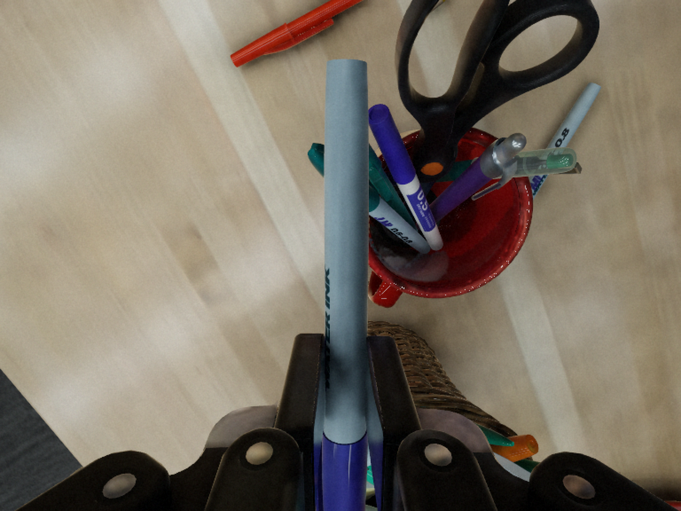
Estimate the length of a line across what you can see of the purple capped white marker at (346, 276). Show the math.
Physical span ≈ 8.8 cm
Edges: (346, 59), (346, 443)
Span in pixels = 443 - 59 = 384 px
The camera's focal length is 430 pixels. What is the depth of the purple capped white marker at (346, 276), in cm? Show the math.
Distance = focal length · physical span / span in pixels = 430 · 8.8 / 384 = 9.9 cm
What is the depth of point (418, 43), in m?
0.265
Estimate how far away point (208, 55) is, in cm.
26.7
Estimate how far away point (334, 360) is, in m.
0.101
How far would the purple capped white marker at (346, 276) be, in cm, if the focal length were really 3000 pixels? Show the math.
Distance = focal length · physical span / span in pixels = 3000 · 8.8 / 384 = 68.8 cm
